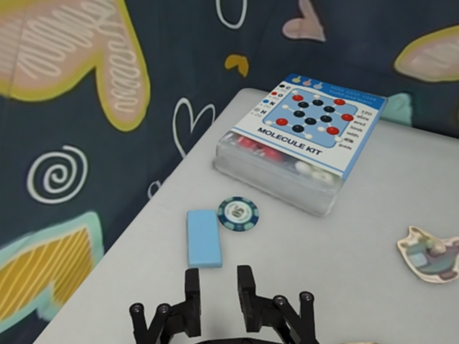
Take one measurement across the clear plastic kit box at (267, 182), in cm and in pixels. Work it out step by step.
Physical size ≈ 12.6 cm
Opposite edges: (215, 163), (331, 206)
Apparent size = √((331 − 215)² + (206 − 163)²) = 124 px
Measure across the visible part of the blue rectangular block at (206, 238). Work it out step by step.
Physical size ≈ 2.9 cm
Opposite edges: (187, 239), (219, 238)
Apparent size = √((219 − 187)² + (239 − 238)²) = 32 px
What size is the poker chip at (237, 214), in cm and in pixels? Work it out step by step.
Physical size ≈ 4.0 cm
Opposite edges: (217, 214), (258, 214)
Apparent size = 258 − 217 = 41 px
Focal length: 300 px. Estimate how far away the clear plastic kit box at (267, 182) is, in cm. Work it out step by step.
Distance from the camera = focal length × physical size ÷ apparent size = 300 × 12.6 ÷ 124 = 30.5 cm
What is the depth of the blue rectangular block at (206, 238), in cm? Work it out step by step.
Distance from the camera = focal length × physical size ÷ apparent size = 300 × 2.9 ÷ 32 = 27.2 cm
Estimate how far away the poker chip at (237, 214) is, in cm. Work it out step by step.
Distance from the camera = focal length × physical size ÷ apparent size = 300 × 4.0 ÷ 41 = 29.3 cm
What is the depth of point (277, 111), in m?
0.358
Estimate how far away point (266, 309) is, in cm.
15.1
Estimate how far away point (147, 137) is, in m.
0.299
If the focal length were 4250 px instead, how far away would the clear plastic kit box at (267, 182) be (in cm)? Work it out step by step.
Distance from the camera = focal length × physical size ÷ apparent size = 4250 × 12.6 ÷ 124 = 431.9 cm
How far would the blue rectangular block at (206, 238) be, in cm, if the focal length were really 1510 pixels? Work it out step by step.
Distance from the camera = focal length × physical size ÷ apparent size = 1510 × 2.9 ÷ 32 = 136.8 cm
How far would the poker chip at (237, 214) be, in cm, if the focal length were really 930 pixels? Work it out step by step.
Distance from the camera = focal length × physical size ÷ apparent size = 930 × 4.0 ÷ 41 = 90.7 cm
